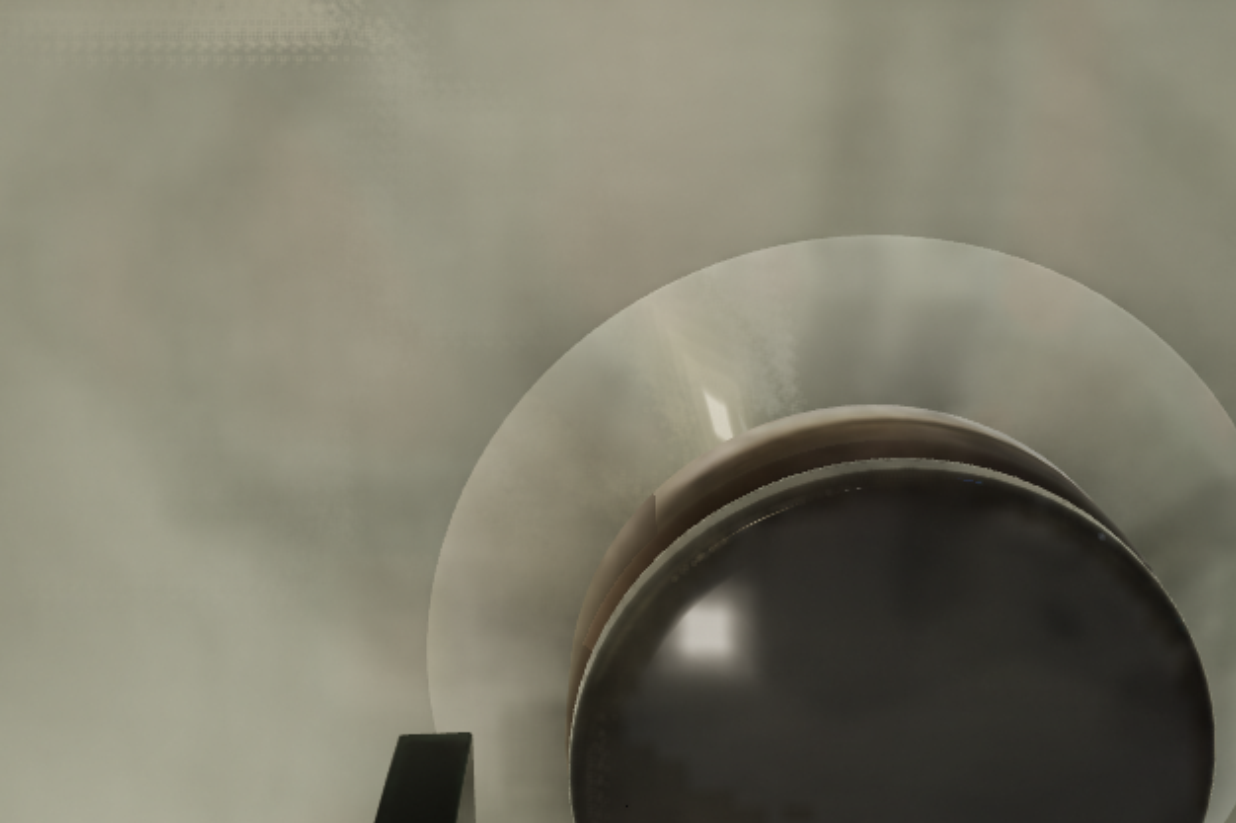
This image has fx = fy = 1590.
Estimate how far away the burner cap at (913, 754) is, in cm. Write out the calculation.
Physical span ≈ 6.6 cm
Edge pixels: (568, 754), (1215, 754)
Span in the image = 1215 - 568 = 647 px
Distance = focal length · physical span / span in the image = 1590 · 6.6 / 647 = 16.2 cm
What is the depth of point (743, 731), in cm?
16.2
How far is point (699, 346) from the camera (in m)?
0.179
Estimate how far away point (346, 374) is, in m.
0.183
